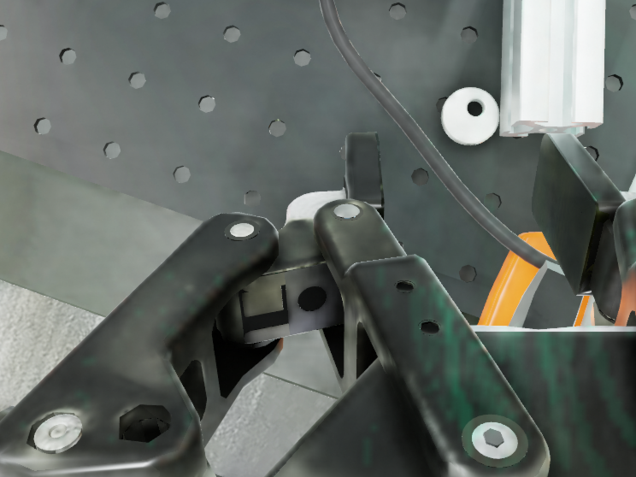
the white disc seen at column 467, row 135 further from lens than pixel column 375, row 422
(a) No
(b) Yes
(b) Yes
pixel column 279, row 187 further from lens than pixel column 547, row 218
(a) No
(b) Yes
(b) Yes
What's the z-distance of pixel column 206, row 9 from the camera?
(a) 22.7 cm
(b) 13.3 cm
(a) 22.7 cm
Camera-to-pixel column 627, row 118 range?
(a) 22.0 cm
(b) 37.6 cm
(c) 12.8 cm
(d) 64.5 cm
(a) 22.0 cm
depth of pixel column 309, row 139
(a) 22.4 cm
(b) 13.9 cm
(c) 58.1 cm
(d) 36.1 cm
(a) 22.4 cm
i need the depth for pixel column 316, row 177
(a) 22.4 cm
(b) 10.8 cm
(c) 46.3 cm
(a) 22.4 cm
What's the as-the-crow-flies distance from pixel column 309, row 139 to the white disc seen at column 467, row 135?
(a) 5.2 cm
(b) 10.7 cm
(a) 5.2 cm
